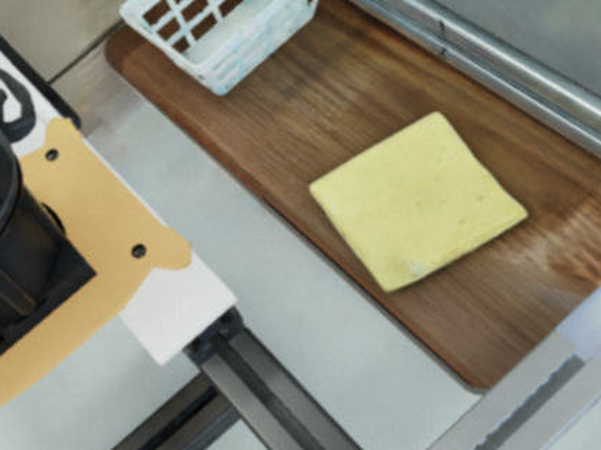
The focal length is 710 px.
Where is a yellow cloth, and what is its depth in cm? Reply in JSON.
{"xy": [402, 180], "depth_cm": 49.0}
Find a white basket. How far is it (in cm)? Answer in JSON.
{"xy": [219, 56], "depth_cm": 50.9}
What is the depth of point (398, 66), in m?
0.540
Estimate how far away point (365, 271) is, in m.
0.475
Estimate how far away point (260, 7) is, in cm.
60.1
